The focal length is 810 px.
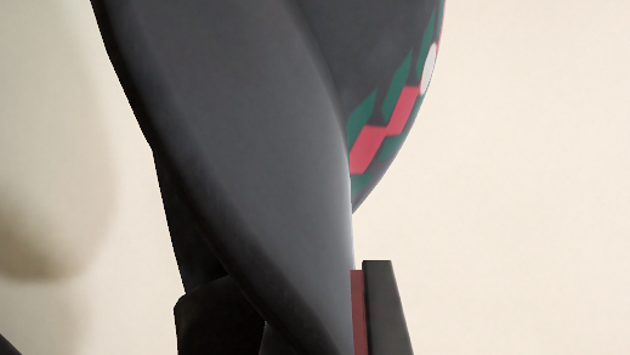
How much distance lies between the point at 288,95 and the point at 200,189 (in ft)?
0.133

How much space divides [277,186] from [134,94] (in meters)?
0.023

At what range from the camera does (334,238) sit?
0.386ft

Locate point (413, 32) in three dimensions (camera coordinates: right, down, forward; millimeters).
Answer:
(22, -32, 177)

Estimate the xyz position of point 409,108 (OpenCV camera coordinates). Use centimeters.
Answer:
(2.2, -1.6, 18.5)

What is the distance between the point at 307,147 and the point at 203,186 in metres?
0.037

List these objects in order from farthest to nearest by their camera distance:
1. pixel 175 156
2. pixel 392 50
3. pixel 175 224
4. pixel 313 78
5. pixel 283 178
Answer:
pixel 175 224 > pixel 392 50 > pixel 313 78 > pixel 283 178 > pixel 175 156

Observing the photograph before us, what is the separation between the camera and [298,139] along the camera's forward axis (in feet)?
0.385

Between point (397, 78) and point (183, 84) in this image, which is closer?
point (183, 84)

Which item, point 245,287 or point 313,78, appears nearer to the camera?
point 245,287

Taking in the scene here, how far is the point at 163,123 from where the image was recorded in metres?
0.085

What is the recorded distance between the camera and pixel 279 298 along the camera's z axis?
0.088m

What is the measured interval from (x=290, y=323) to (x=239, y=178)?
1.8cm

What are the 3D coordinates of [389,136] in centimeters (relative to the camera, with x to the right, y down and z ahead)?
(1.6, -0.9, 17.8)

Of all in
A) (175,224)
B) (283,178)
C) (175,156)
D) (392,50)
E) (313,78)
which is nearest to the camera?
(175,156)

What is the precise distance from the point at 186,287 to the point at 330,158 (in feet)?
0.500

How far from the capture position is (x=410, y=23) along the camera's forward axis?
0.578ft

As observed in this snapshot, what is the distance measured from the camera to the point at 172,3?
10.3 centimetres

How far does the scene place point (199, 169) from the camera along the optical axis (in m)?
0.086

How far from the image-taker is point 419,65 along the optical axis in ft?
0.600

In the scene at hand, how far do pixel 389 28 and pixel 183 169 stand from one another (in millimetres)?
93

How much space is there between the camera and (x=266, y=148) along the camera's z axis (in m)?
0.105

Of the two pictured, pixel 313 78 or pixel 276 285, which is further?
pixel 313 78
